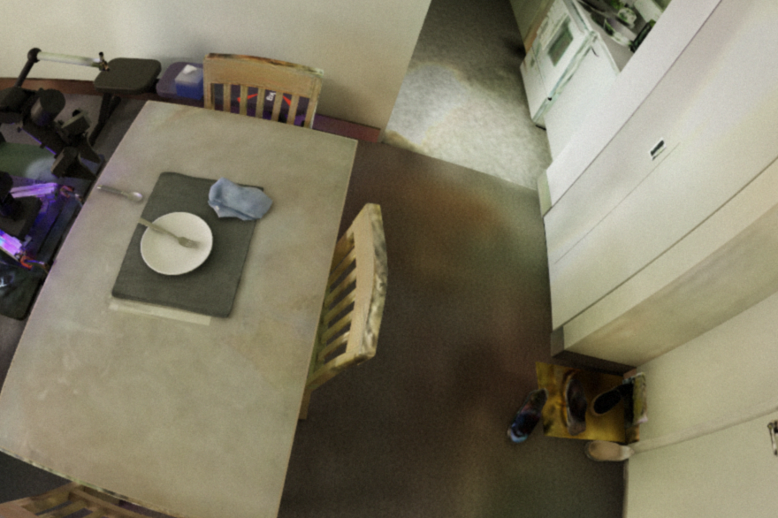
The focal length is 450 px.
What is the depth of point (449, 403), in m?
1.896
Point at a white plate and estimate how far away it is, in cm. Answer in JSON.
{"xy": [169, 255], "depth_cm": 114.0}
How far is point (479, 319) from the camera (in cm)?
209.5
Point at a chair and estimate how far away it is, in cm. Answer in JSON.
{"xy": [279, 80], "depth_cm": 138.8}
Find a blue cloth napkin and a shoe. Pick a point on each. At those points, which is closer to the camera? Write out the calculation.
Blue cloth napkin: pixel (223, 204), depth: about 122.5 cm
Shoe: pixel (534, 399), depth: about 188.3 cm
Comparison: 122.5 < 188.3
Answer: blue cloth napkin
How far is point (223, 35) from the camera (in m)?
1.955
